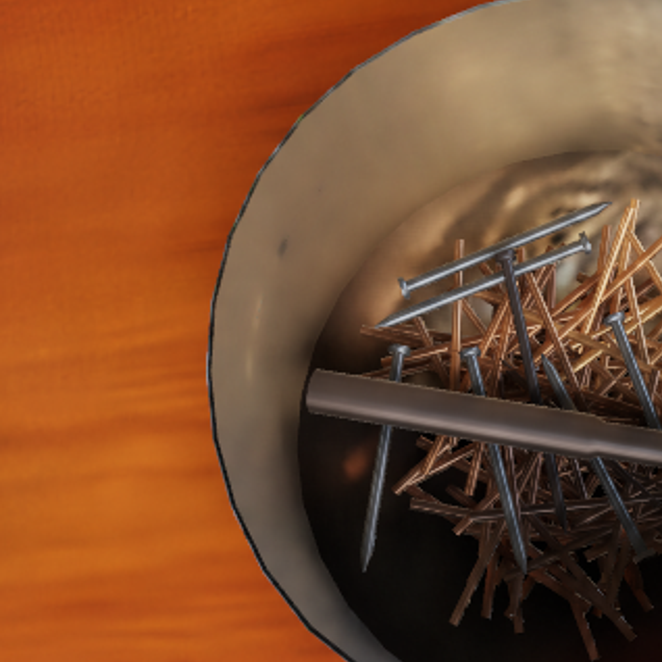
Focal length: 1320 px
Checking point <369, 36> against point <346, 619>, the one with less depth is point <346, 619>.
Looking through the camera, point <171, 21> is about 0.28 meters away.
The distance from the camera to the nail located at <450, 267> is 0.23 meters.
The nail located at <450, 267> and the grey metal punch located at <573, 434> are 0.04 meters apart.
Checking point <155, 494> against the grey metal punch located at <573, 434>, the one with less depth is the grey metal punch located at <573, 434>.
